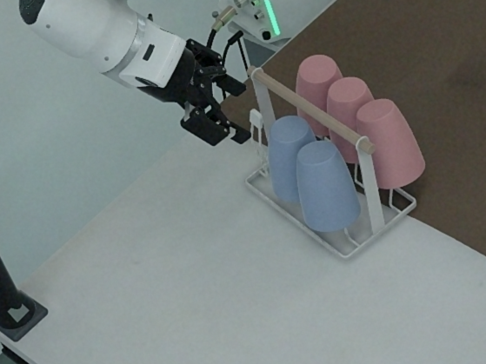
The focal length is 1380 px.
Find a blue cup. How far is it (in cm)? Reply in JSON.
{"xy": [316, 162], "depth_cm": 178.4}
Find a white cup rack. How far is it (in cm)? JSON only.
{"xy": [263, 104], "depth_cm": 195.1}
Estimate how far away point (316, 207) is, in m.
1.810
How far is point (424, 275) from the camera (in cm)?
182.0
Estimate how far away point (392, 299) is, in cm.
180.5
